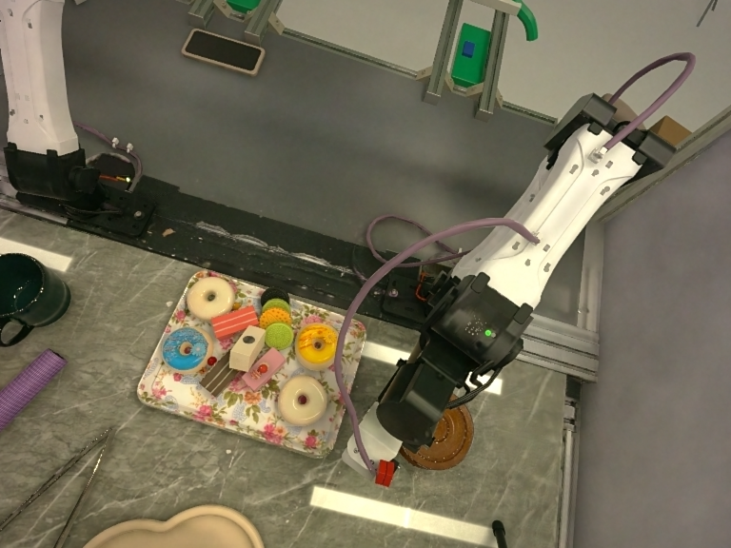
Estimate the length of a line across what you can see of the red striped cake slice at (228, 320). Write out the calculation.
Actual size ≈ 6.4 cm
Edge pixels: (213, 326), (254, 312)
Size in pixels = √((254 - 213)² + (326 - 312)²) = 43 px
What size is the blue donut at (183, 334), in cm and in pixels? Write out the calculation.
Actual size ≈ 6.9 cm
Edge pixels: (187, 326), (187, 373)
Size in pixels = 373 - 326 = 47 px
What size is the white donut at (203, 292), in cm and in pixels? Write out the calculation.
Actual size ≈ 7.0 cm
Edge pixels: (188, 308), (232, 288)
Size in pixels = √((232 - 188)² + (308 - 288)²) = 48 px
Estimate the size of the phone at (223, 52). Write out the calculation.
Actual size ≈ 15.2 cm
Edge pixels: (185, 41), (260, 63)
Size in pixels = √((260 - 185)² + (63 - 41)²) = 78 px
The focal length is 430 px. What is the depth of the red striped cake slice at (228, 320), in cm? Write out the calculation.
Depth = focal length · actual size / size in pixels = 430 · 6.4 / 43 = 64.0 cm
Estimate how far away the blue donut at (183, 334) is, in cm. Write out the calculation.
Depth = focal length · actual size / size in pixels = 430 · 6.9 / 47 = 63.1 cm
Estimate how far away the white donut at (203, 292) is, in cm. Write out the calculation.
Depth = focal length · actual size / size in pixels = 430 · 7.0 / 48 = 62.7 cm
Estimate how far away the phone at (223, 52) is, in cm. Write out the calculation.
Depth = focal length · actual size / size in pixels = 430 · 15.2 / 78 = 83.8 cm
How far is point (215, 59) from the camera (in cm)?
84.0
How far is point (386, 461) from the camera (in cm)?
44.9
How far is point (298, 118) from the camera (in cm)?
83.5
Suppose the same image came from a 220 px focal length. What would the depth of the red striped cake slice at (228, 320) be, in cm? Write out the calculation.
Depth = focal length · actual size / size in pixels = 220 · 6.4 / 43 = 32.7 cm
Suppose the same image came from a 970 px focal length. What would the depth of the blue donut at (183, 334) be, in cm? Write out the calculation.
Depth = focal length · actual size / size in pixels = 970 · 6.9 / 47 = 142.4 cm
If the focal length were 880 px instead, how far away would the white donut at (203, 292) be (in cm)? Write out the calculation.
Depth = focal length · actual size / size in pixels = 880 · 7.0 / 48 = 128.3 cm
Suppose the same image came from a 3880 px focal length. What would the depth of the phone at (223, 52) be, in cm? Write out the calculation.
Depth = focal length · actual size / size in pixels = 3880 · 15.2 / 78 = 756.1 cm
